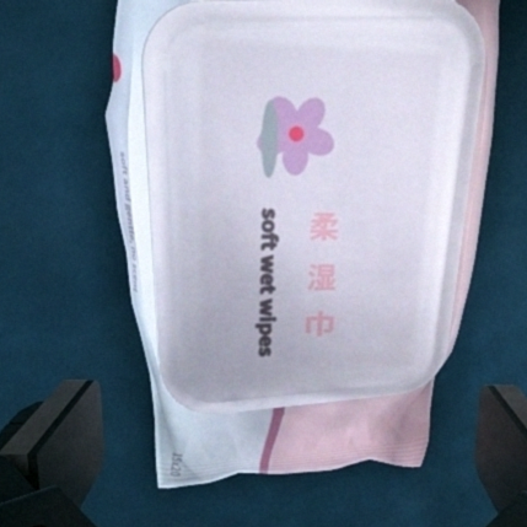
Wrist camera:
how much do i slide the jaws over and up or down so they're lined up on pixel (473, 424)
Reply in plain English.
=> The horizontal and vertical correction to target pixel (473, 424) is 65mm right and 39mm down.
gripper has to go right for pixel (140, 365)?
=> no
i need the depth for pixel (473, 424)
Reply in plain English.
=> Pixel (473, 424) appears at a camera distance of 238mm.
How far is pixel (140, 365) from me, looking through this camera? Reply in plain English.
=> The z-distance from the camera to pixel (140, 365) is 207mm.
